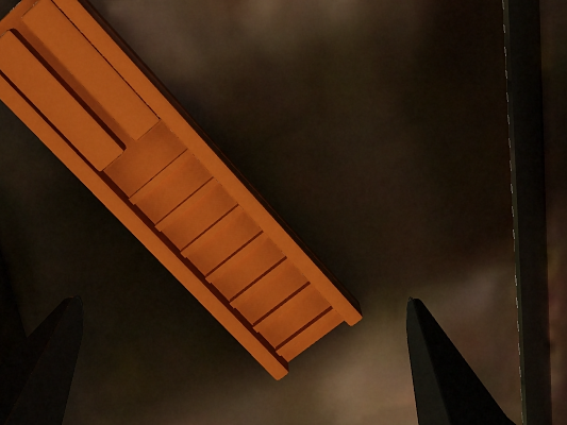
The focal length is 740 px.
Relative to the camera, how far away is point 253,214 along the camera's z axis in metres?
0.12

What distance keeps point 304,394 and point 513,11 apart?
7.6 centimetres

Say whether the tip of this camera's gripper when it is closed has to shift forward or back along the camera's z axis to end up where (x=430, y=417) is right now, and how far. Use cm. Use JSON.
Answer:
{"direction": "back", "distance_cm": 1.8}

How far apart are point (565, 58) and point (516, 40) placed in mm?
12

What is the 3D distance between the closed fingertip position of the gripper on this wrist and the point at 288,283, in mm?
13

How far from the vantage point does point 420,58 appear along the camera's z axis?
0.11m

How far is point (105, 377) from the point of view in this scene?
0.433 ft

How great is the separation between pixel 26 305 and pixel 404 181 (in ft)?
0.22

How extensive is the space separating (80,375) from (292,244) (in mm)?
47

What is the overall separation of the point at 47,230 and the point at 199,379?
0.123ft

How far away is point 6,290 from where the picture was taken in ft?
0.45

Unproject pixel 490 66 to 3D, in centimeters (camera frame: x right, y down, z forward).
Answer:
(3.2, -2.3, 11.5)

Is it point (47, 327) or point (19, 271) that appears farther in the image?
point (19, 271)

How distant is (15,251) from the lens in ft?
0.41

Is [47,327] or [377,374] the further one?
[377,374]

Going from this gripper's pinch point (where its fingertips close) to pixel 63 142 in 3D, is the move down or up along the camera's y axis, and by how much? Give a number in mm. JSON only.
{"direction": "up", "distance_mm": 25}

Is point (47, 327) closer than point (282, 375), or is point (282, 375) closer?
point (47, 327)

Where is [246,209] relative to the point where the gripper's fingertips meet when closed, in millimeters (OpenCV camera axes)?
(0, -15, 3)

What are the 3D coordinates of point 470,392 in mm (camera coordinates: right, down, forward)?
(22, 21, 88)

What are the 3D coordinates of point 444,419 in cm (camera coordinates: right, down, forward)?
(1.9, 2.4, 8.6)

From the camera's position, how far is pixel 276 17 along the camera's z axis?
0.11 metres

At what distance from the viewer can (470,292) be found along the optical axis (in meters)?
0.13

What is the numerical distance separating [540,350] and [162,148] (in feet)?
0.26

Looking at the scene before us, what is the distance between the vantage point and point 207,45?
0.11m

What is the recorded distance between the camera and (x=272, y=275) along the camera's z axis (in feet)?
0.40
